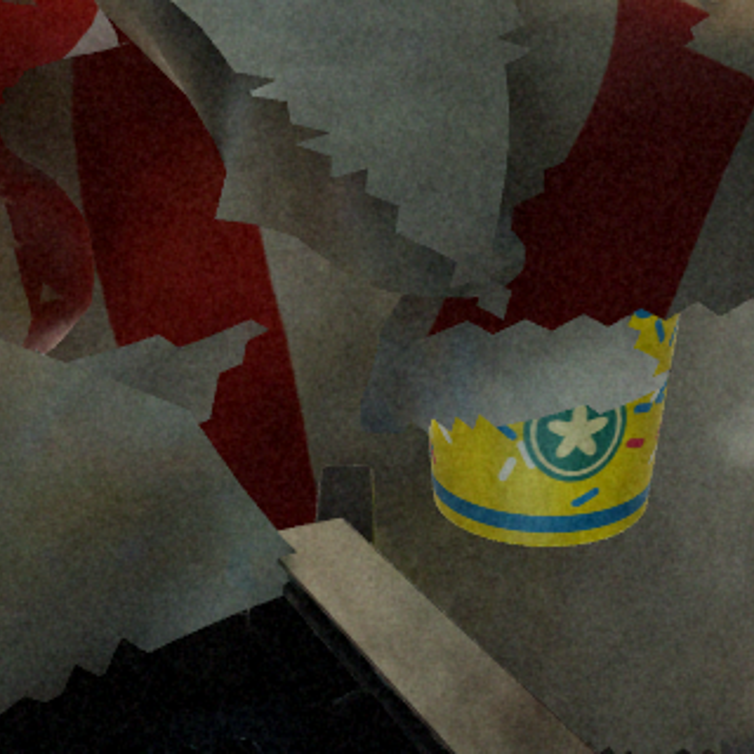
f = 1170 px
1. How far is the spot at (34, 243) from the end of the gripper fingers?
0.086 m
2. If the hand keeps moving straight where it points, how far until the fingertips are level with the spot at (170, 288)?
0.043 m
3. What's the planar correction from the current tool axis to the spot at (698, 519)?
Right by 0.038 m, then down by 0.028 m
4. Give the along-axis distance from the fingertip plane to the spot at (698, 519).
0.058 m
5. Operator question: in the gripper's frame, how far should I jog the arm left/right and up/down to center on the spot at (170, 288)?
Left by 0.062 m, then up by 0.024 m
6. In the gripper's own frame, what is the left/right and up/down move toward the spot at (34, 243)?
Left by 0.076 m, then up by 0.039 m
